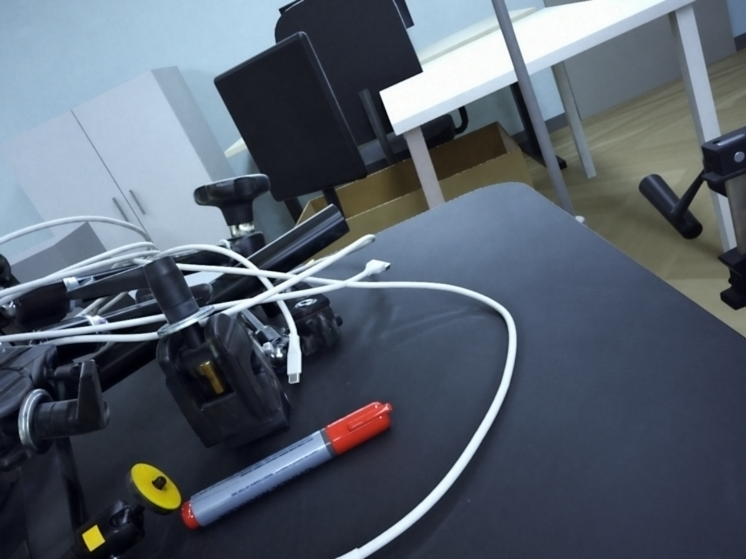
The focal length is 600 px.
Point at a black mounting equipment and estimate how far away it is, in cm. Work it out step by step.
Position in the image: (240, 355)
Edge pixels: (141, 265), (288, 426)
Apparent size = √((288 - 141)² + (426 - 265)²) = 218 px
Actual size ≈ 14.2 cm
Distance = focal length × actual size / apparent size = 600 × 14.2 / 218 = 39.1 cm
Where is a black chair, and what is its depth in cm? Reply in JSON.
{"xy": [257, 100], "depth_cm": 177.8}
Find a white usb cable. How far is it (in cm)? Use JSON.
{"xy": [232, 311], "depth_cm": 38.9}
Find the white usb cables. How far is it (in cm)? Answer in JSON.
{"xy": [492, 415], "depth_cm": 31.7}
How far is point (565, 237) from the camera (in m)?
0.483
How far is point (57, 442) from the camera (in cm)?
39.8
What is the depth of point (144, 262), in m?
0.483
